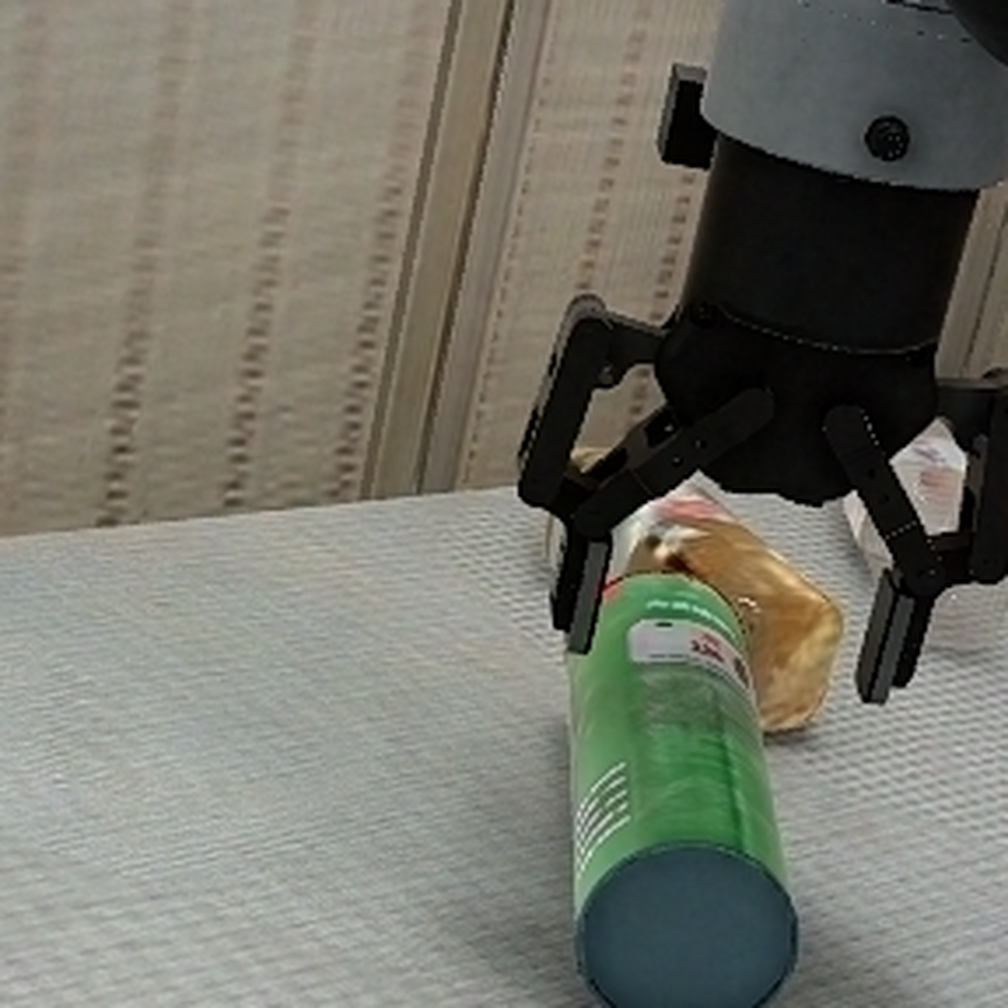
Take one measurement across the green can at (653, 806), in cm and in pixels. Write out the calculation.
Real size ≈ 6.1 cm
Edge pixels: (574, 821), (769, 785)
Size in pixels = √((769 - 574)² + (821 - 785)²) = 198 px
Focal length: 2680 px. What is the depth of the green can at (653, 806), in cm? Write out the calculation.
Distance from the camera = focal length × real size / size in pixels = 2680 × 6.1 / 198 = 82.6 cm
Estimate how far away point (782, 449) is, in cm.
77.4
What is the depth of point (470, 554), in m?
1.091
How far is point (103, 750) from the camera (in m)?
0.871
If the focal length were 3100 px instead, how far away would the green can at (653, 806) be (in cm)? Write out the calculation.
Distance from the camera = focal length × real size / size in pixels = 3100 × 6.1 / 198 = 95.5 cm
